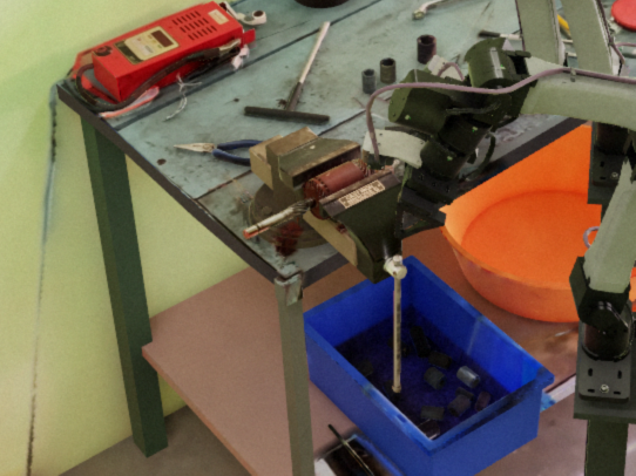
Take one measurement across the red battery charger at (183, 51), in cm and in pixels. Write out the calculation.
Real size ≈ 27.2 cm
Edges: (102, 85), (242, 27)
Size in pixels = √((242 - 102)² + (85 - 27)²) = 152 px
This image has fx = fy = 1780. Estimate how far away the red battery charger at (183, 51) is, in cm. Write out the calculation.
Depth = focal length × real size / size in pixels = 1780 × 27.2 / 152 = 318.5 cm
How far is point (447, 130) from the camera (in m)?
2.26
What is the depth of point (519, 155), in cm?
296.7
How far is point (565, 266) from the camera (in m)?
3.65
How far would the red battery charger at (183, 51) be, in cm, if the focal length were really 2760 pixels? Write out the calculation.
Depth = focal length × real size / size in pixels = 2760 × 27.2 / 152 = 493.9 cm
